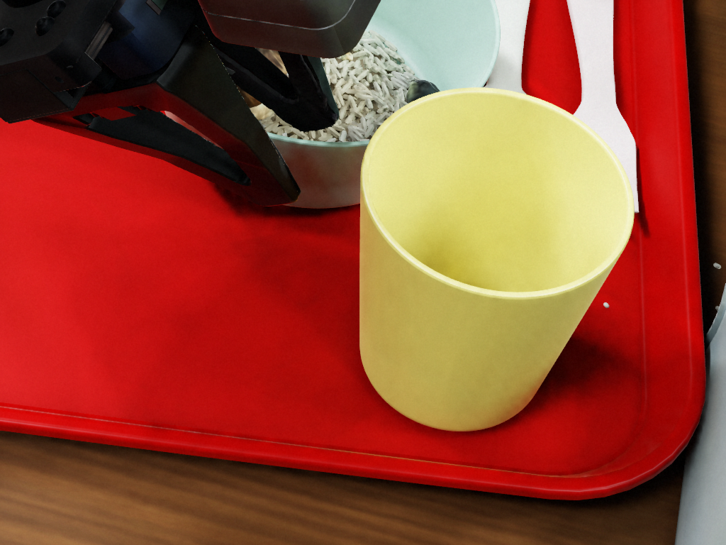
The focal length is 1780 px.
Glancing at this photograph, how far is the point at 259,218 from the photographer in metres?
0.58

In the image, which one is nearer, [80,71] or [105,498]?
[80,71]

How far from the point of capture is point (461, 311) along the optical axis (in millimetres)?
478

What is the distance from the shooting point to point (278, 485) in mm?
529

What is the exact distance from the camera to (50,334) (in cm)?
54.6

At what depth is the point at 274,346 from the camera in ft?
1.82

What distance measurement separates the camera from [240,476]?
52.9 cm

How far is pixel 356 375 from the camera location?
1.807ft

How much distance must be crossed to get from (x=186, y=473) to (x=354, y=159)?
0.360 ft

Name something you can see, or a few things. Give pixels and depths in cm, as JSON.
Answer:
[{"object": "yellow cup", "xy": [525, 183], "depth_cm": 53.5}]

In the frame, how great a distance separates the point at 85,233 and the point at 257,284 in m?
0.06

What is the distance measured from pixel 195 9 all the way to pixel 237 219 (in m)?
0.12

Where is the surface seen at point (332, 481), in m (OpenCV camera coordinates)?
(-0.009, 0.062, 0.532)

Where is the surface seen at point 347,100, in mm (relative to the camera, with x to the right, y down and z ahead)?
(-5, -59, 610)

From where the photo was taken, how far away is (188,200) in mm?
586

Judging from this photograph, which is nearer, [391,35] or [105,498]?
[105,498]

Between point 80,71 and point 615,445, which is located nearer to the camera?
point 80,71

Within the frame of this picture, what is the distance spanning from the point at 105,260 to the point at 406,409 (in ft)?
0.36
